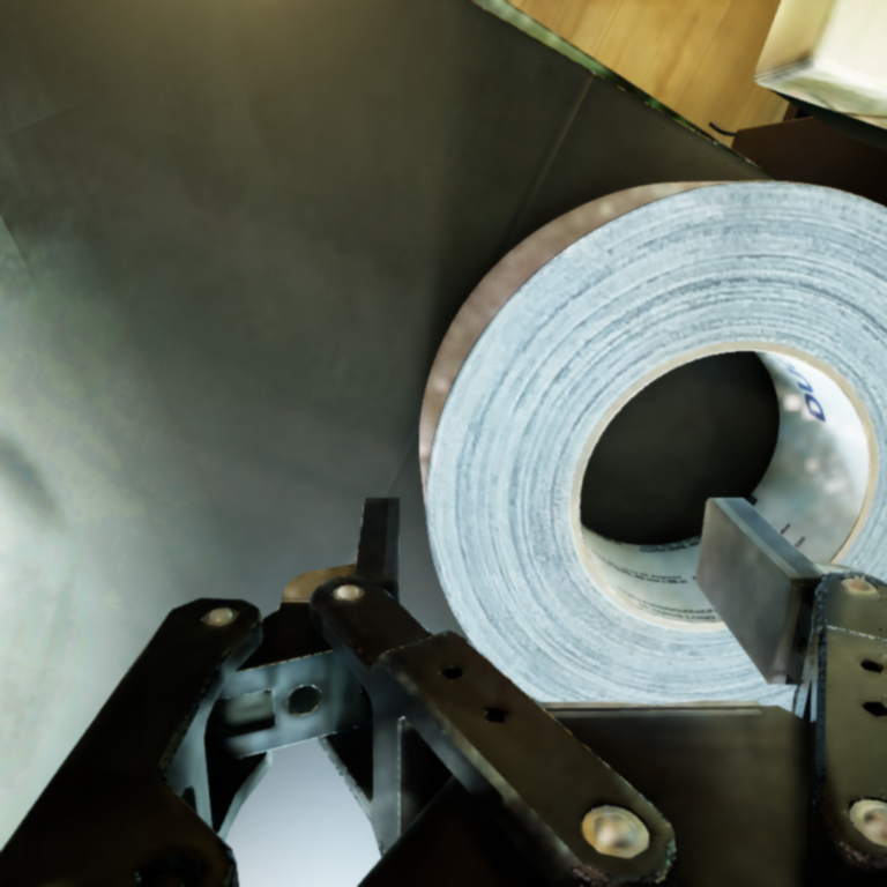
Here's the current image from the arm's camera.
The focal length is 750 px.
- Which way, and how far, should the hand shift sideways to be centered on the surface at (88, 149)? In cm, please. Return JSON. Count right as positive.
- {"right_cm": -11.6}
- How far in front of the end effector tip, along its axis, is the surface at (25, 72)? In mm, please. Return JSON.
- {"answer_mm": 67}
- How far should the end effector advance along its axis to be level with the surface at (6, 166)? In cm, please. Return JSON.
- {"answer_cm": 6.7}
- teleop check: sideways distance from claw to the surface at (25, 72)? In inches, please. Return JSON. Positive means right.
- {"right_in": -5.1}
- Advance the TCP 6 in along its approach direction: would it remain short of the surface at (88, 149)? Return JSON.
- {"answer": false}
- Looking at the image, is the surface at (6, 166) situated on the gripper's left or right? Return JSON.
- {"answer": "left"}
